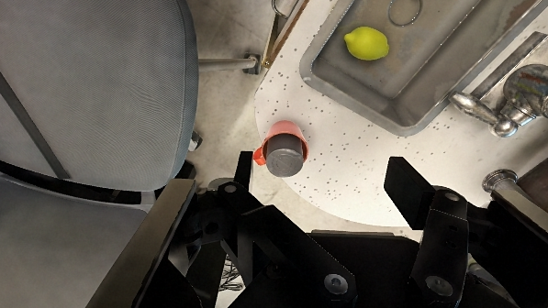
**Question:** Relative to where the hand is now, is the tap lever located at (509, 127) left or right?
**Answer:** Right.

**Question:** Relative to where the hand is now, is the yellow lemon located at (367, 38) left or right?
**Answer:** Right.

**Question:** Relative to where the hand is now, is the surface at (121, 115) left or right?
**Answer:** Left.

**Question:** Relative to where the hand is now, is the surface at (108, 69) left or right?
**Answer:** Left.

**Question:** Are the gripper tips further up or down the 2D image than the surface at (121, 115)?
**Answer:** Down.

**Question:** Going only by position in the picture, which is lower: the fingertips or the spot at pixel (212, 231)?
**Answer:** The spot at pixel (212, 231).

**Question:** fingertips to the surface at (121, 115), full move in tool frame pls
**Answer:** 0.292 meters to the left, 0.083 meters down, 0.317 meters forward.

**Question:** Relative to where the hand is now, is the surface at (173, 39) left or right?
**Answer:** Left.

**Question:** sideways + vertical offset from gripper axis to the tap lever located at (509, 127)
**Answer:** 0.225 meters to the right, 0.030 meters down.

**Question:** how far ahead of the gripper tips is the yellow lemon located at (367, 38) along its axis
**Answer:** 0.205 meters.

